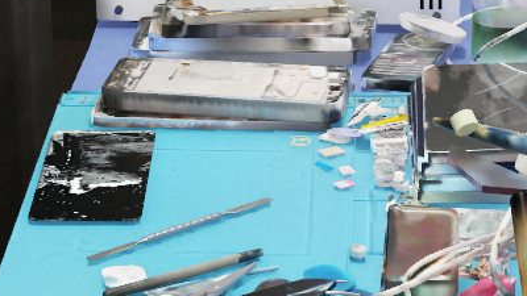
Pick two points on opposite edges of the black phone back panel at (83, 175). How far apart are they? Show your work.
True size ≈ 7.3 cm
Endpoints: (39, 175), (148, 175)
Size in the image = 148 − 39 = 109 px
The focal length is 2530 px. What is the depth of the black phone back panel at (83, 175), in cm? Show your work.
Depth = focal length × true size / size in the image = 2530 × 7.3 / 109 = 169.4 cm
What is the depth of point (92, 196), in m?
1.659
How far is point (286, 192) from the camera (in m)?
1.665
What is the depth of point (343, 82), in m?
1.806
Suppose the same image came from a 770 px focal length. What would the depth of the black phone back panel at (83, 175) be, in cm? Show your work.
Depth = focal length × true size / size in the image = 770 × 7.3 / 109 = 51.6 cm
